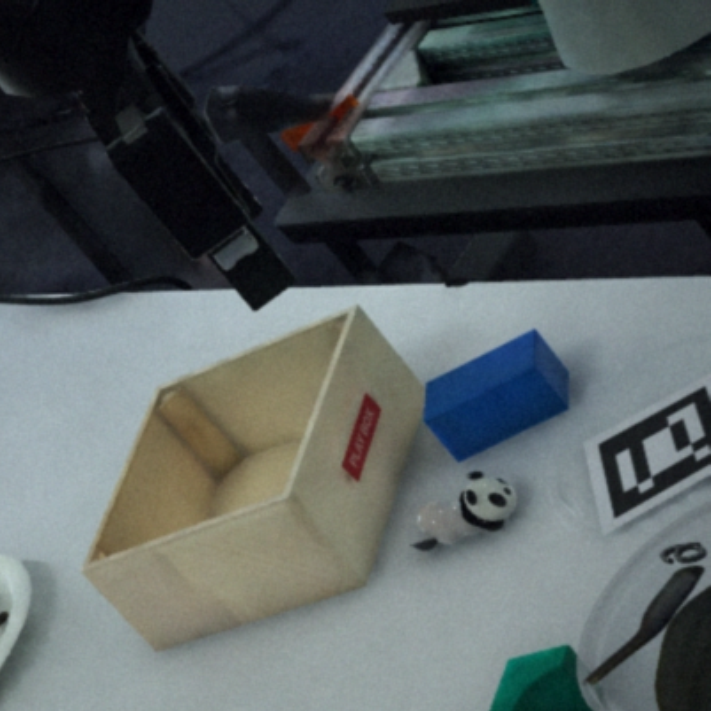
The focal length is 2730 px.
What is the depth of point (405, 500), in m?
1.280
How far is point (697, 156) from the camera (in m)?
1.365
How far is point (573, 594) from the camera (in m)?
1.145
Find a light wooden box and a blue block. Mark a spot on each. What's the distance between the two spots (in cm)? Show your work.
Light wooden box: at (327, 401), depth ≈ 126.6 cm
Blue block: at (474, 410), depth ≈ 125.2 cm
Difference in the image plane ≈ 6.7 cm
Depth difference = 126.6 - 125.2 = 1.4 cm
Distance = √(difference in the image plane² + depth difference²) = √(6.7² + 1.4²) = 6.8 cm
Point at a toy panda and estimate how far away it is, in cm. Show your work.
Position in the image: (490, 495)
Edge pixels: (418, 549), (508, 483)
Apparent span = √((508 - 418)² + (549 - 483)²) = 112 px
Real span ≈ 5.2 cm
Distance from the camera = focal length × real span / apparent span = 2730 × 5.2 / 112 = 126.8 cm
